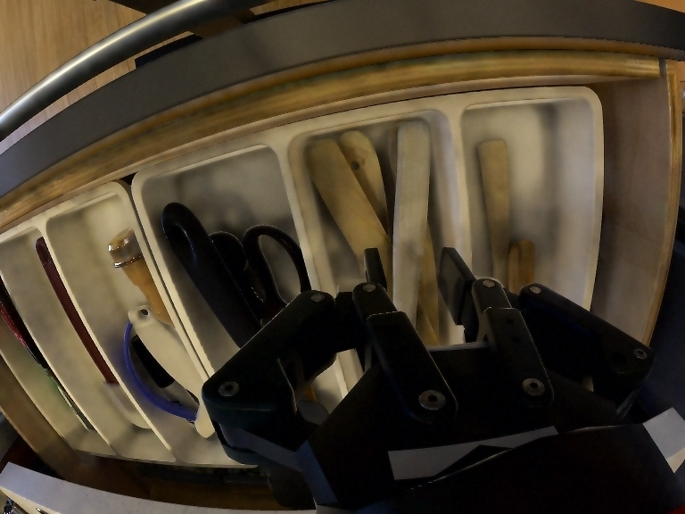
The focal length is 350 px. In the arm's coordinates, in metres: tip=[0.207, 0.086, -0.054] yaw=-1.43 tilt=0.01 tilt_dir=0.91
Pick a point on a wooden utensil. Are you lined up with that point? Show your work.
Wooden utensil: at (498, 154)
Spot straight below the gripper: (399, 241)
Offset right in the picture ≈ 0.069 m
Offset up in the picture ≈ 0.048 m
Picture right, in the arm's axes = (cos(yaw), sin(yaw)) = (cos(-1.43), sin(-1.43)) = (0.140, -0.990)
Picture up, in the arm's axes = (-sin(yaw), cos(yaw)) = (0.990, 0.140)
Move = offset right * picture right + offset up * picture up = 0.069 * (0.140, -0.990) + 0.048 * (0.990, 0.140) = (0.057, -0.062) m
New position = tip + move = (0.207, 0.086) + (0.057, -0.062) = (0.264, 0.024) m
Length of the move = sqrt(0.057^2 + (-0.062)^2) = 0.084 m
Lined up (within 0.02 m)? 0.084 >= 0.02, so no
